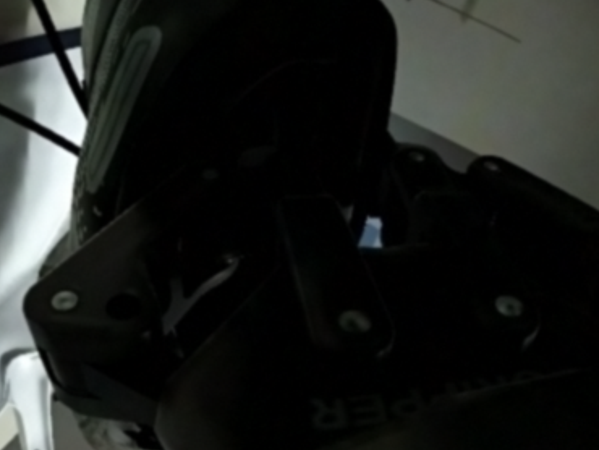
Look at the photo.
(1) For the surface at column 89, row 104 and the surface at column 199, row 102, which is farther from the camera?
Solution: The surface at column 89, row 104
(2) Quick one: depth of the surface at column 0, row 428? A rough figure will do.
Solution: Roughly 41 cm
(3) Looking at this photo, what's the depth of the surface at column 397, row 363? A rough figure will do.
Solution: Roughly 8 cm
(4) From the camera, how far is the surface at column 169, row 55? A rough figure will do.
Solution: Roughly 10 cm
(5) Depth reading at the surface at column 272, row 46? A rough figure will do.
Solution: Roughly 9 cm
